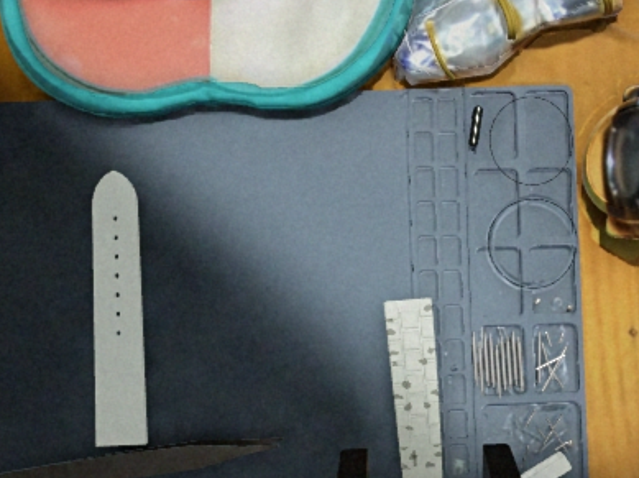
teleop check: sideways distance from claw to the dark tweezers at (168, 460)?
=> 0.089 m to the left
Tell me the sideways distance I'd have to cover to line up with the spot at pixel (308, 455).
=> 0.040 m to the left
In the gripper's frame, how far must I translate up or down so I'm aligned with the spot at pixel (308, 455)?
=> 0.034 m down
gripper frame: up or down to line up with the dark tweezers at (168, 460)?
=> down
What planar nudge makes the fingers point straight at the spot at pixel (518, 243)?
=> 0.039 m to the right / 0.039 m up
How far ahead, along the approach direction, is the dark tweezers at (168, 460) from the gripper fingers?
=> 0.045 m
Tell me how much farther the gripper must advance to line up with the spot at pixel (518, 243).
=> 0.080 m
